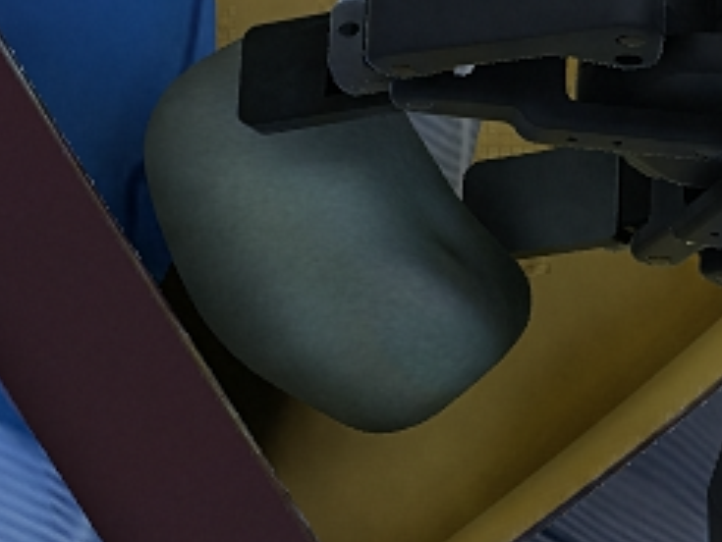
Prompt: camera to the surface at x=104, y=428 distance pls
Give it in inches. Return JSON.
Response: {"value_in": 42.6}

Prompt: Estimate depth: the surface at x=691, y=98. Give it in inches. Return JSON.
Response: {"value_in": 41.4}

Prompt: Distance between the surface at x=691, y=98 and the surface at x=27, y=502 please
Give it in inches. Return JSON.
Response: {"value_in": 6.2}

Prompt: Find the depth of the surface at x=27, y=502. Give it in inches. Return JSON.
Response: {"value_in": 42.8}

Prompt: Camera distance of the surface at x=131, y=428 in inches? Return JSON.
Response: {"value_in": 42.4}

